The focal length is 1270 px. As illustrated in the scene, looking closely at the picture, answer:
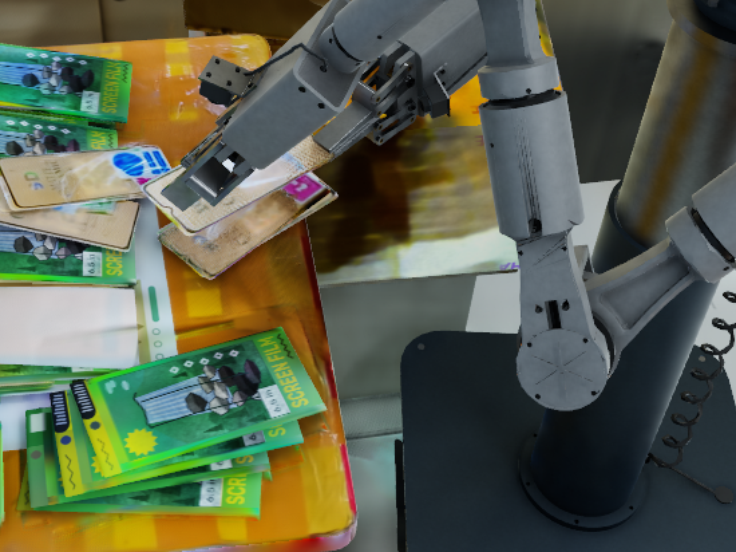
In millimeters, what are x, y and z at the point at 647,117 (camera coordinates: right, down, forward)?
(305, -174, 1393)

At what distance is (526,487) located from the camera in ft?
6.234

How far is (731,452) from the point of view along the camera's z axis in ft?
6.510

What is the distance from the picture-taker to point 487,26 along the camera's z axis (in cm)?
80.9

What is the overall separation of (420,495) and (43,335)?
36.71 inches

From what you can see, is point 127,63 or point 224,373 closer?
point 224,373

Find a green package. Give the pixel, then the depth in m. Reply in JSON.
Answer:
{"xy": [188, 402], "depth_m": 1.027}

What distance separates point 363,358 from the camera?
2.213 meters

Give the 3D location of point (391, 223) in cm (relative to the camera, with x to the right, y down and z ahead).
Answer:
(3.1, -6.9, 166.6)

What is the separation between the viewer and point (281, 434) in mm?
1024

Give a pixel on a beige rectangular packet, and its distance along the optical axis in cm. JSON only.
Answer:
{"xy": [66, 177], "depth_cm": 118.0}

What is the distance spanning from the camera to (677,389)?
2.055 meters

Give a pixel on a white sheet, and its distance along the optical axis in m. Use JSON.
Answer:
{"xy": [30, 318], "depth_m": 1.079}

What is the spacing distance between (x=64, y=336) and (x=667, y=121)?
26.50 inches

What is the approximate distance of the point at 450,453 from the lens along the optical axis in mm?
1942

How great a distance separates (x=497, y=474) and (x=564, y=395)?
1.081m

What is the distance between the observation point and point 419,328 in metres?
2.183

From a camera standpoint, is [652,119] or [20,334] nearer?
[20,334]

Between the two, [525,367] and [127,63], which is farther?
[127,63]

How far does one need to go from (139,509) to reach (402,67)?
474 millimetres
